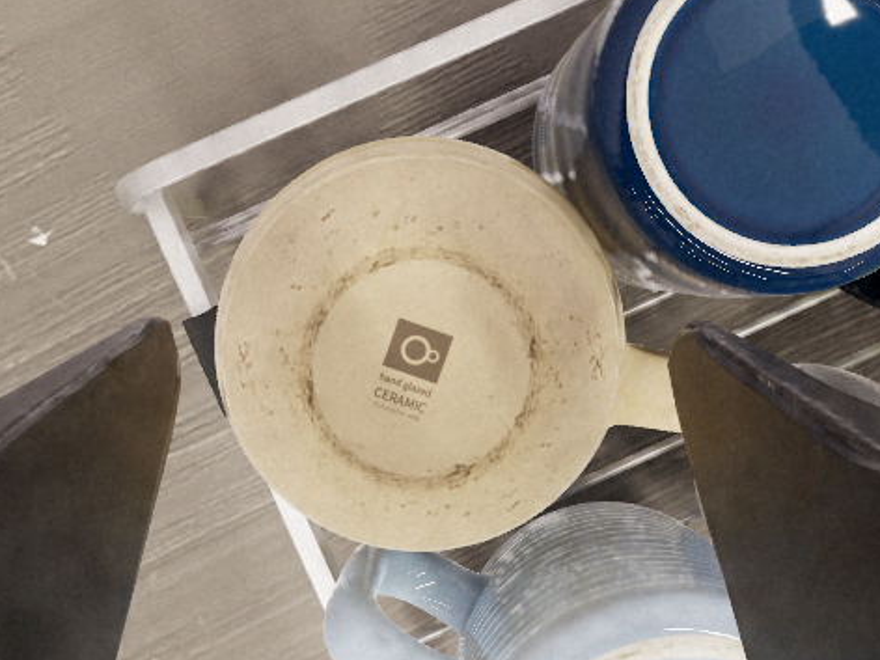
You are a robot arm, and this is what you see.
Q1. How much do the fingers need to go left or right to get in line with the tan cup at <358, 379>? Use a full sentence.
A1. The lateral move that lines the hand up with the tan cup at <358, 379> is 1.4 cm left.

Q2. How much do the fingers need to go left or right to get in line with the dark blue cup at <811, 92>? Use a full sentence.
A2. The lateral move that lines the hand up with the dark blue cup at <811, 92> is 8.3 cm right.

Q3. How much do the fingers need to go left or right to get in line with the metal dish rack at <174, 235>? Use a full sentence.
A3. The lateral move that lines the hand up with the metal dish rack at <174, 235> is 7.1 cm left.

Q4. How much do the fingers need to go left or right to get in line with the spot at <860, 161>? Use a full sentence.
A4. The lateral move that lines the hand up with the spot at <860, 161> is 9.2 cm right.

